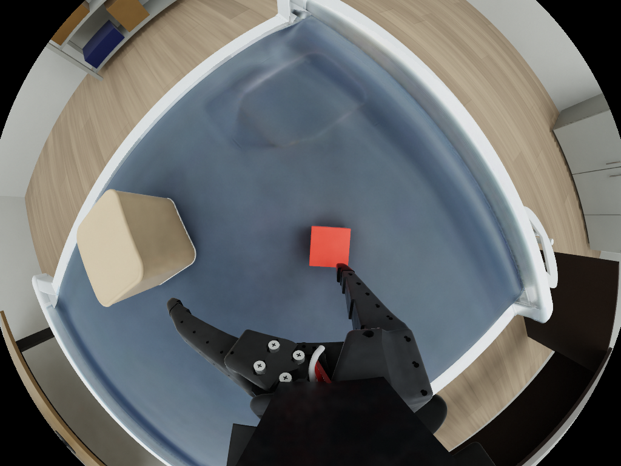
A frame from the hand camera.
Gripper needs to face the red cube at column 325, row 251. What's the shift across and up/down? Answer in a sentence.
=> I'd say 0.7 centimetres to the right and 0.0 centimetres up.
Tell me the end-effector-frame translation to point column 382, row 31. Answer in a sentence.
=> Measured from the fingertips in the gripper's frame, point column 382, row 31 lies 7.0 centimetres to the right, 19.5 centimetres up and 11.7 centimetres forward.
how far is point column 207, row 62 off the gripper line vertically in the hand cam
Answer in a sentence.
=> Moving 17.3 centimetres up aligns it.
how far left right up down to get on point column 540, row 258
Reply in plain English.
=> 26.4 centimetres to the right and 1.1 centimetres down, then it's aligned.
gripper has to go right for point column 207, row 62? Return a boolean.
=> false
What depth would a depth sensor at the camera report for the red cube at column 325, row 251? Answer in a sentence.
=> I'd say 16.5 centimetres.
